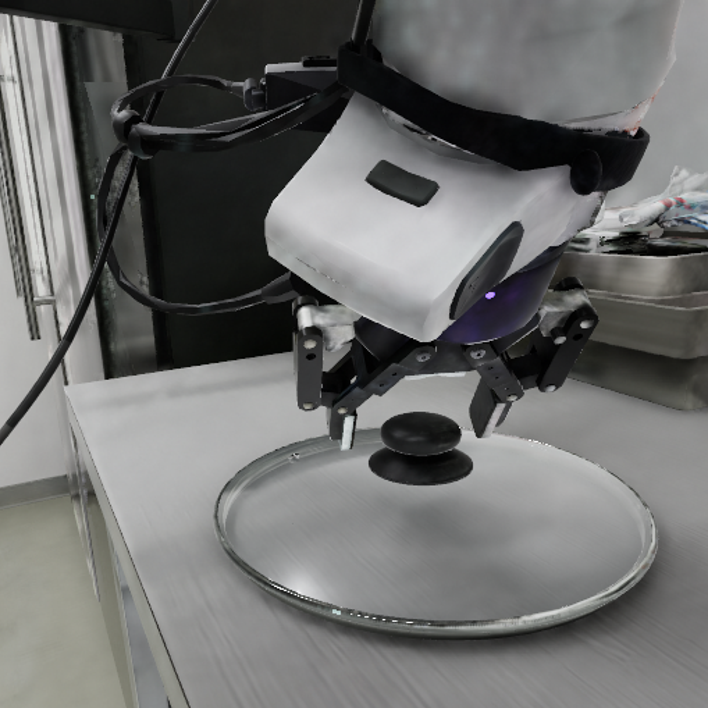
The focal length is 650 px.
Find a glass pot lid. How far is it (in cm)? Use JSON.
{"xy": [404, 523], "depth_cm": 32.1}
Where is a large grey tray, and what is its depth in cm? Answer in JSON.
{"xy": [662, 335], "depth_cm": 51.2}
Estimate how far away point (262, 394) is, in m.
0.646
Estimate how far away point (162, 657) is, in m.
0.302
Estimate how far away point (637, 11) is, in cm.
16.0
